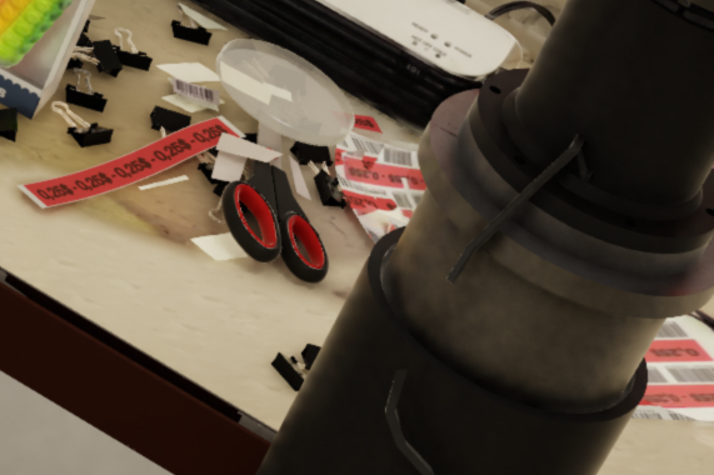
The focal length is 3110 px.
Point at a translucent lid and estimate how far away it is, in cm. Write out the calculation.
Pixel: (326, 119)
Edges: (220, 53), (349, 131)
Span in pixels = √((349 − 220)² + (131 − 53)²) = 151 px
Real span ≈ 10.2 cm
Distance = focal length × real span ÷ span in pixels = 3110 × 10.2 ÷ 151 = 210.1 cm
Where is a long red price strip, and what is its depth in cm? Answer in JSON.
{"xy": [150, 155], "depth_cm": 197.5}
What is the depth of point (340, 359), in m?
1.576
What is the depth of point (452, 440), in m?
1.536
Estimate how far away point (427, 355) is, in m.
1.529
